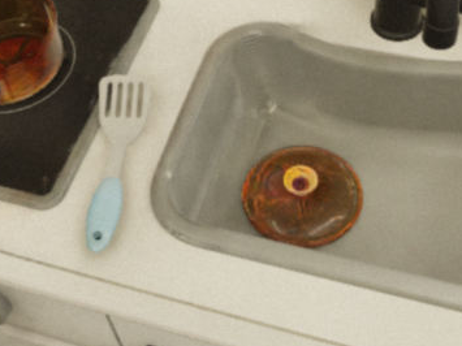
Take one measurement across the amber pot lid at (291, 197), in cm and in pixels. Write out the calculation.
True span ≈ 8.2 cm
Edges: (242, 197), (362, 197)
Span in the image = 362 - 242 = 120 px
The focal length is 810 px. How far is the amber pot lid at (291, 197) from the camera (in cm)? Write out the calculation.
Depth = focal length * true span / span in the image = 810 * 8.2 / 120 = 55.3 cm
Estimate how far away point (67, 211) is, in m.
0.500
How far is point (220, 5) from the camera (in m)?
0.601
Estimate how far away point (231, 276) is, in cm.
45.9
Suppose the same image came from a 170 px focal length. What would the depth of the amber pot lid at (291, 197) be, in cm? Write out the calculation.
Depth = focal length * true span / span in the image = 170 * 8.2 / 120 = 11.6 cm
